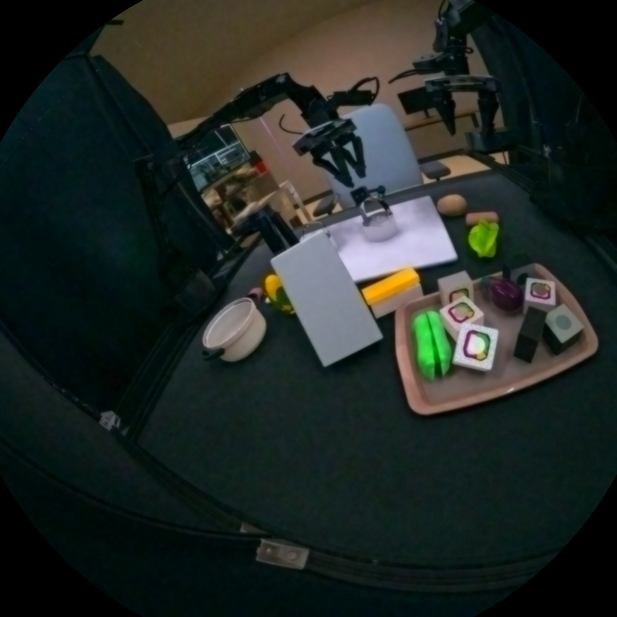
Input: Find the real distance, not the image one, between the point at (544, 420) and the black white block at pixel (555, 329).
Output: 84 mm
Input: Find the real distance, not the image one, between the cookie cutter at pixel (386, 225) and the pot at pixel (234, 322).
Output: 343 mm
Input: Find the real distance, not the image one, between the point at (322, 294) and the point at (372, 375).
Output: 105 mm
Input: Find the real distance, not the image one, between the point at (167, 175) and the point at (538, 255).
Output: 1074 mm
